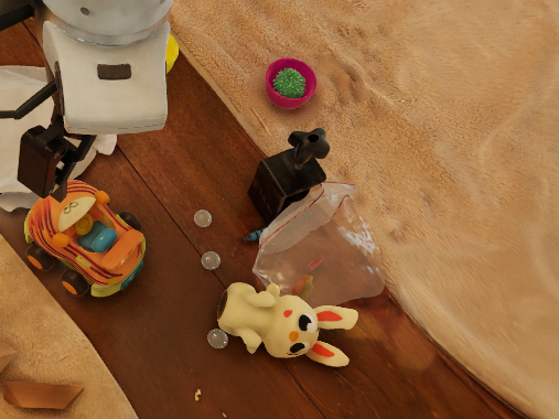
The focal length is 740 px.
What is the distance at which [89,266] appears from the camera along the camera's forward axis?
0.68 m

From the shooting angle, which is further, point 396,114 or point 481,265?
point 396,114

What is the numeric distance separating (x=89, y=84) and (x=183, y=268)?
0.34 metres

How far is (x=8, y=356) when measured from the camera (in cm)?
64.0

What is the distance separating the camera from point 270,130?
85.4 cm

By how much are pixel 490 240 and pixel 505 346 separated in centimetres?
12.5

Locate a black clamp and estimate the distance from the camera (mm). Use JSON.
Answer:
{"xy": [271, 194], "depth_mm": 767}

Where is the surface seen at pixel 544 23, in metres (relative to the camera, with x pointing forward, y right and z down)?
(1.054, 0.353, -0.250)

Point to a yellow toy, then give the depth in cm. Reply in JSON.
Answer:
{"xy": [238, 308], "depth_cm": 69.7}

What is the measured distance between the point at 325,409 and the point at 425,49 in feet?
1.61

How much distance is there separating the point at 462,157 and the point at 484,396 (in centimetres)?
28.6

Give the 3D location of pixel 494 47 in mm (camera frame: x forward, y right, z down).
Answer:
(1012, 277, -211)

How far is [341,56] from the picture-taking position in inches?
36.36

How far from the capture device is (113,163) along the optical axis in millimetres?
791

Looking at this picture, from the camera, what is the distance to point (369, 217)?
2.736 feet

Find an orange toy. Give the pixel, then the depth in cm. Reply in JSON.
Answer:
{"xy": [82, 228], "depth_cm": 69.3}

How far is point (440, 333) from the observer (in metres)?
0.79

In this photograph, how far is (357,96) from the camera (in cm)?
91.5
